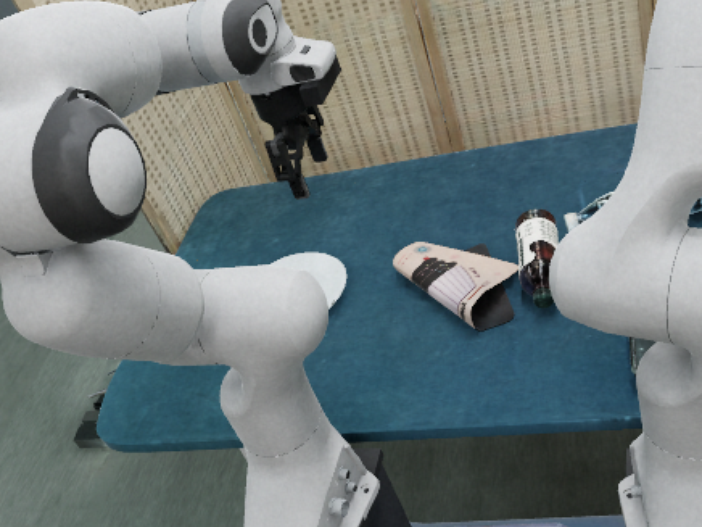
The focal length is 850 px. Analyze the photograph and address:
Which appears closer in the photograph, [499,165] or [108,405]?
[108,405]

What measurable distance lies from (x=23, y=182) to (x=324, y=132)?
1.53m

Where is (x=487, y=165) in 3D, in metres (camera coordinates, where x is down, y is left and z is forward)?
(-0.190, -0.264, 1.649)

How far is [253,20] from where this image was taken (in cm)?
98.1

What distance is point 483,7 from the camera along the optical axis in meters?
1.86

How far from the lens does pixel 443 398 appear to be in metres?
1.23

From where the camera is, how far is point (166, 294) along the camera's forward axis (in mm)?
784

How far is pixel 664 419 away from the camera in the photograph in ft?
2.77

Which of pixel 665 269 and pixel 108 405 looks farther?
pixel 108 405

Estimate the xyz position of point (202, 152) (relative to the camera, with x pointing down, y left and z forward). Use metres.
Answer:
(-0.249, 0.334, 1.915)

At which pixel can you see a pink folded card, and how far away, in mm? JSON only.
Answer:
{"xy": [441, 276], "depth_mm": 1368}

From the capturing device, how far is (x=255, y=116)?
2.12 metres

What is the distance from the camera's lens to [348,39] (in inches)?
77.04

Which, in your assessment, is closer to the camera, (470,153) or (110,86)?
(110,86)

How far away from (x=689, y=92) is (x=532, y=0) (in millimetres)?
1190

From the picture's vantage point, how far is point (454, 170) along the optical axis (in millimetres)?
1671

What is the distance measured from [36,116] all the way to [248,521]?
2.027 ft

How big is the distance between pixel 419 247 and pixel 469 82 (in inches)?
26.10

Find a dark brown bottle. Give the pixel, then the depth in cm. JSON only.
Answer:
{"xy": [532, 268], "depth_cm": 128.8}
